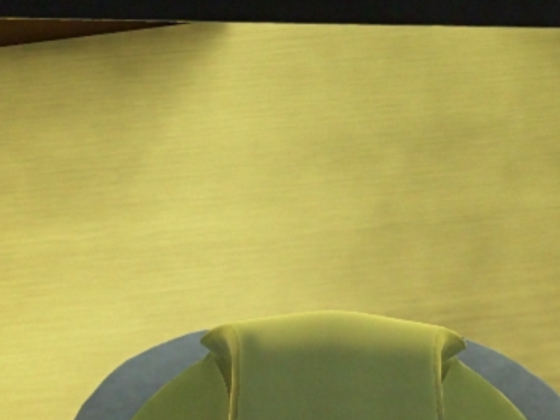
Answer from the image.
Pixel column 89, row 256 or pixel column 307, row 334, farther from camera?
Pixel column 89, row 256.
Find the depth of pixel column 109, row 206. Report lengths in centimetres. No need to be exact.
31 cm.
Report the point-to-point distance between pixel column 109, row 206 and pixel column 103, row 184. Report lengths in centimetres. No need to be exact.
1 cm.
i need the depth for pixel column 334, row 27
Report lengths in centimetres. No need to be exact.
36 cm.
